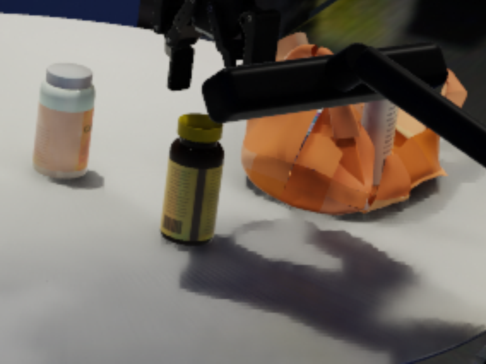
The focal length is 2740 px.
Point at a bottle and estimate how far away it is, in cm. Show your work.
Location: (183, 221)
Opposite edges: (185, 246), (198, 142)
Size in the image = √((198 - 185)² + (246 - 142)²) = 105 px
Actual size ≈ 9.3 cm
Depth = focal length · actual size / size in the image = 2740 · 9.3 / 105 = 242.7 cm
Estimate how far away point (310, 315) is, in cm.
225.9
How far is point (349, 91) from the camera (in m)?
1.732
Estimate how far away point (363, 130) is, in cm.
248.0
